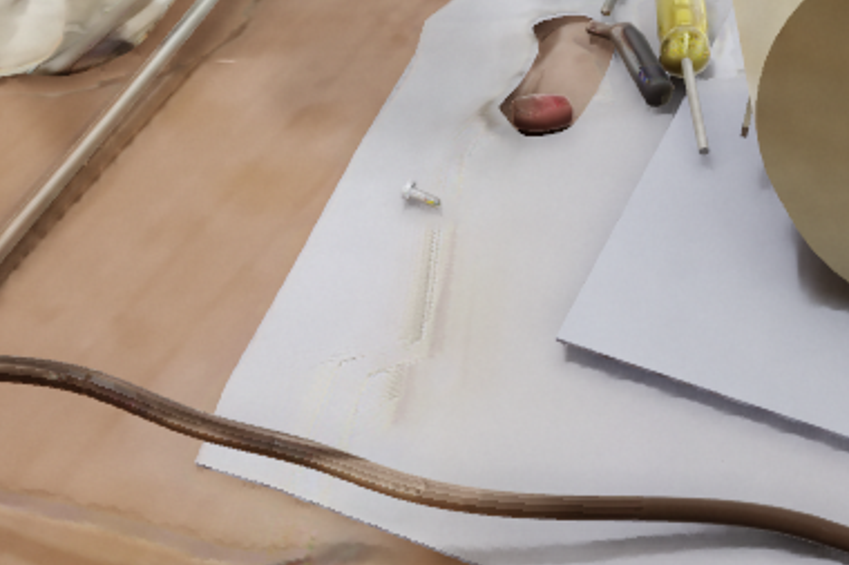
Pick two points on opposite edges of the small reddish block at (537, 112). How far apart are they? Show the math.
Actual size ≈ 1.9 cm
Endpoints: (511, 112), (573, 112)
Apparent size = 573 - 511 = 62 px
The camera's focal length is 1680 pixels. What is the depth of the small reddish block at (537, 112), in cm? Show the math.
Distance from the camera = focal length × actual size / apparent size = 1680 × 1.9 / 62 = 51.5 cm
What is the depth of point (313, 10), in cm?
55.1
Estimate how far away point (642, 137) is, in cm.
50.1
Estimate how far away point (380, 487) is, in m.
0.376
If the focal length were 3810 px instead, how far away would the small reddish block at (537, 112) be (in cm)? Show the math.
Distance from the camera = focal length × actual size / apparent size = 3810 × 1.9 / 62 = 116.8 cm
